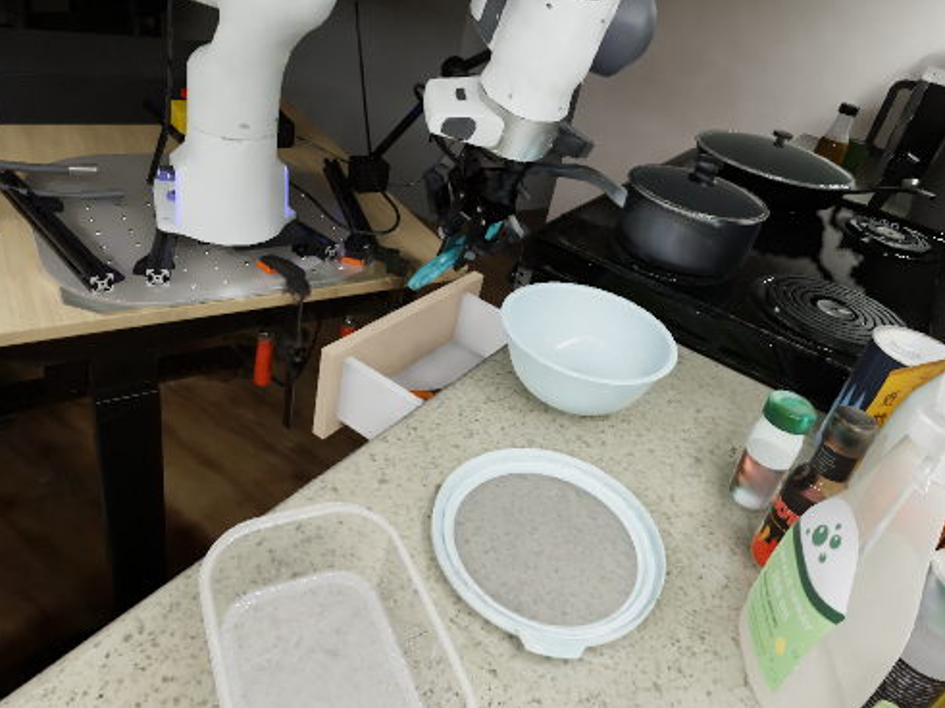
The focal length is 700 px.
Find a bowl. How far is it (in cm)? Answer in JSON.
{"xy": [603, 341], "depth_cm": 80.0}
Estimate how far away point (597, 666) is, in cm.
48.6
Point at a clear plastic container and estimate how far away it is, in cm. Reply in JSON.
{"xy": [289, 676], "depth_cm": 43.6}
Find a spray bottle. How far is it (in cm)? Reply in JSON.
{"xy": [807, 643], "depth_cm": 44.0}
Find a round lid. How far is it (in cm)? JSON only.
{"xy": [595, 543], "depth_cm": 57.5}
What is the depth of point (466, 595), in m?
0.500
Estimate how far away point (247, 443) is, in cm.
178.9
